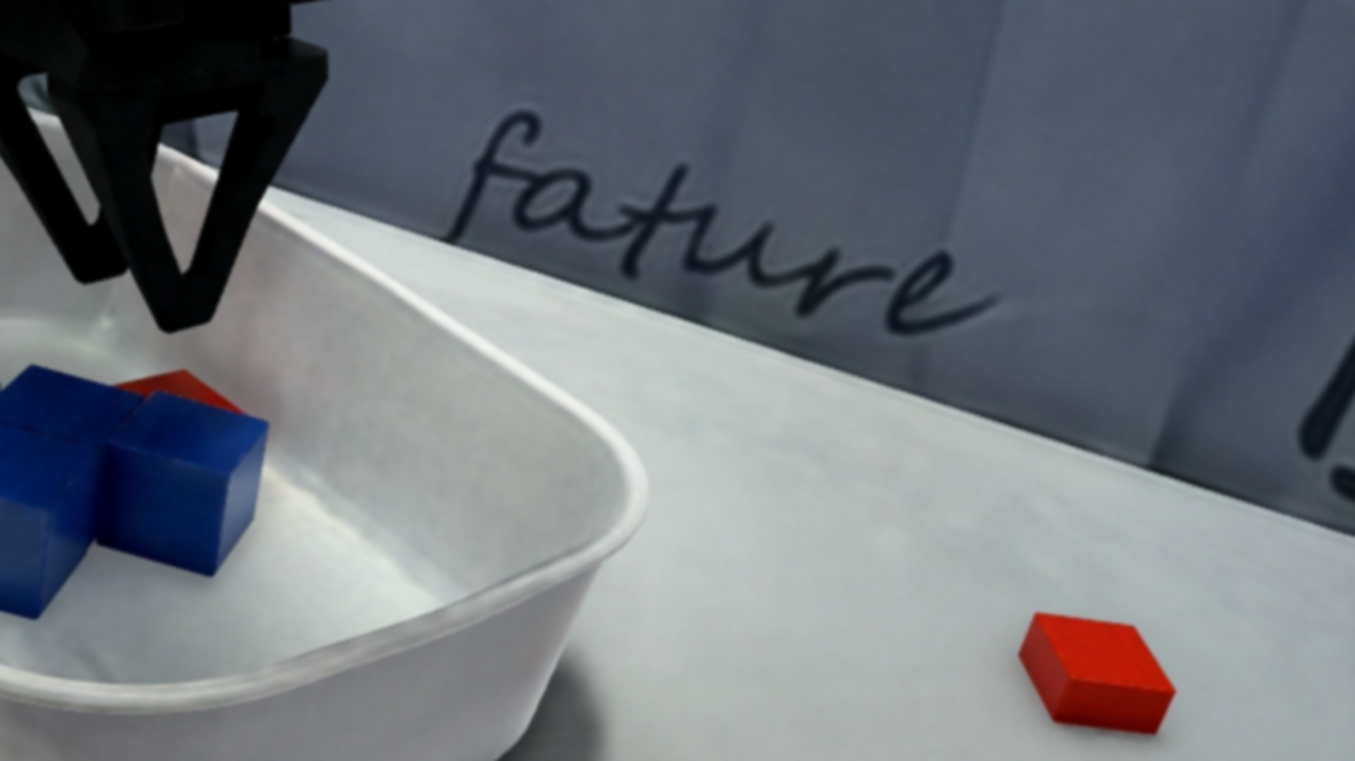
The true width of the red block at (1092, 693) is 1.6 inches.
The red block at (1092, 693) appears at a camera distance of 18.4 inches.
